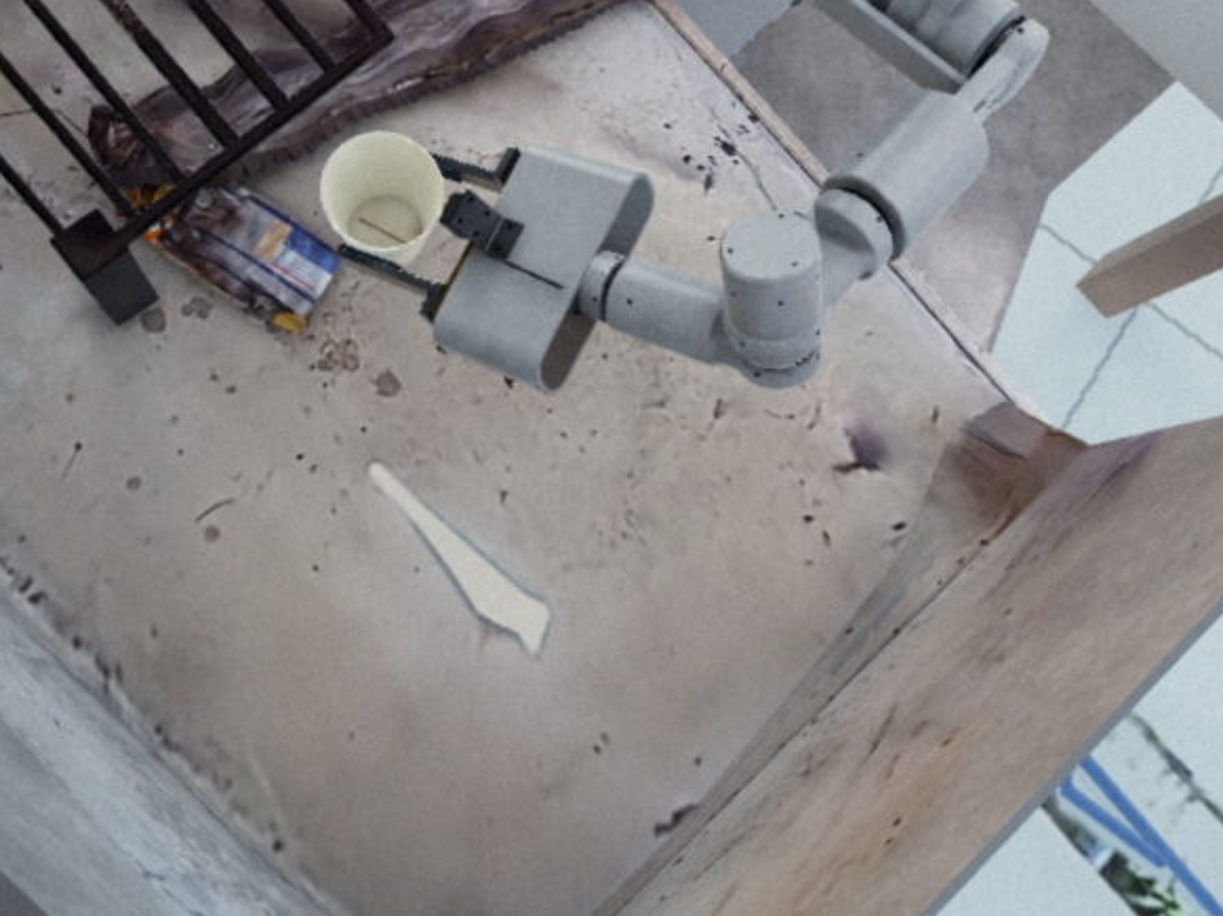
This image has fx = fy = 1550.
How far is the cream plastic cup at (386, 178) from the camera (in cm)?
111.4
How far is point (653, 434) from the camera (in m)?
1.280
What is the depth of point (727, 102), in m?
1.319
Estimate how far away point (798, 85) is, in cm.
227.1
